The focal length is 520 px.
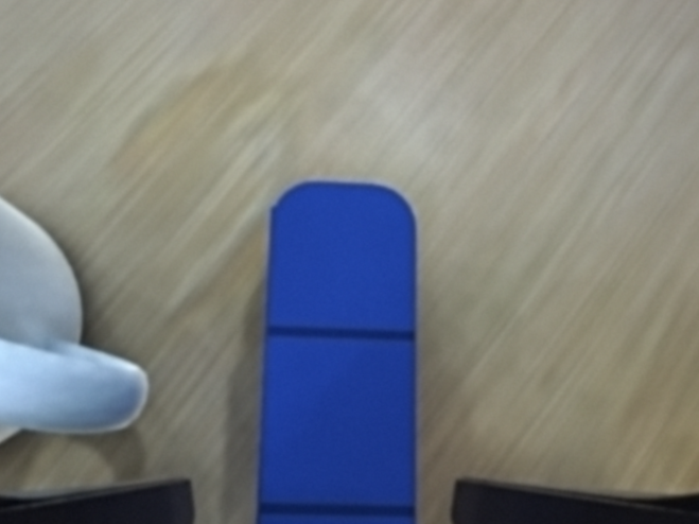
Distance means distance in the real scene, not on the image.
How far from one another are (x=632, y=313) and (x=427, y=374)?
6.8cm

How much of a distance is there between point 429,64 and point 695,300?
114 mm

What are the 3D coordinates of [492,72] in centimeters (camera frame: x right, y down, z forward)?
(4.7, -6.2, 18.2)

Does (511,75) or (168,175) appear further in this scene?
(511,75)

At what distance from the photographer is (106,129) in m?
0.16

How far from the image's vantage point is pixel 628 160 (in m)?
0.18

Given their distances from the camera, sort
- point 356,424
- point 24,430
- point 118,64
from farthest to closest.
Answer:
point 118,64 → point 24,430 → point 356,424

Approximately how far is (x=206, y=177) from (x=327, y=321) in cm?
8.4

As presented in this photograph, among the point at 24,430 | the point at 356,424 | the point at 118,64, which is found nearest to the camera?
the point at 356,424

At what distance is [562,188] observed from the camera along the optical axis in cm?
17.6

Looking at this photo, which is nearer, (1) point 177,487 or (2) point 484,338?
(1) point 177,487

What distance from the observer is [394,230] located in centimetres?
10.4

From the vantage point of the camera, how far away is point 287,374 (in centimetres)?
9.6

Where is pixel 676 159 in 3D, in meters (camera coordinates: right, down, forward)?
(0.107, -0.033, 0.183)

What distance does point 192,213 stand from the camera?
0.16 m

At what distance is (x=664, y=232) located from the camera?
17.7 cm

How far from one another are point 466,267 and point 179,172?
0.09 meters

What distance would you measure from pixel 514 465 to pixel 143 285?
0.12 meters

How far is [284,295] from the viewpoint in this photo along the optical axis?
0.10 meters

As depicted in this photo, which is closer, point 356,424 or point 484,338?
point 356,424

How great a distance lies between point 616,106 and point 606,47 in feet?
0.07

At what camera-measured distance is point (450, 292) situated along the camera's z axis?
163 mm

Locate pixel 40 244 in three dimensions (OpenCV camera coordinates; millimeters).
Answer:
(-79, -4, 128)
